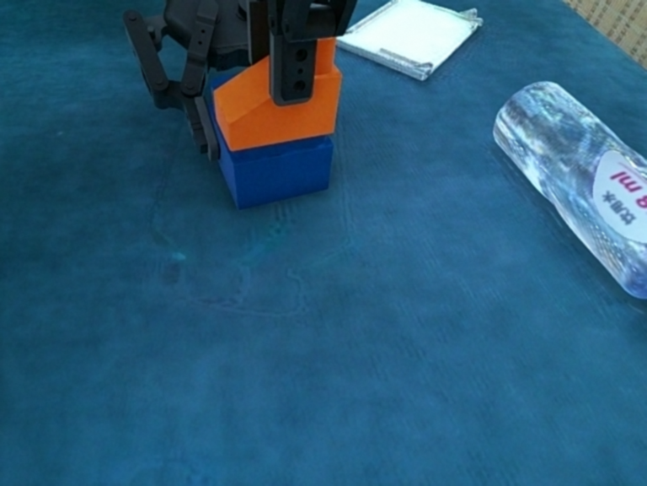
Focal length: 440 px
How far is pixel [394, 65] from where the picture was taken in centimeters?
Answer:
It's 40.9 cm away.
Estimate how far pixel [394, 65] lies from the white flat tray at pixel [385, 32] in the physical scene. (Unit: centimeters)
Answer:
Around 5.9 cm.
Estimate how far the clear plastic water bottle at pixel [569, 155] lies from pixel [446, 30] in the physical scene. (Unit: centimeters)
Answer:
That's roughly 25.2 cm.
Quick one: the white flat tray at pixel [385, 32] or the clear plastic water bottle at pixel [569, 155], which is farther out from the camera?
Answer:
The white flat tray is deeper.
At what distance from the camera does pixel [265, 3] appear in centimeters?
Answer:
It's 22.3 cm away.
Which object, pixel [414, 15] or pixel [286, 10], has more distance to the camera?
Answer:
Pixel [414, 15] is farther.
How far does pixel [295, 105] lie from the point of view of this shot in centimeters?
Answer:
23.8 cm.
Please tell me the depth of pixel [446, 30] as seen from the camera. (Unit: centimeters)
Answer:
The depth is 46.2 cm.
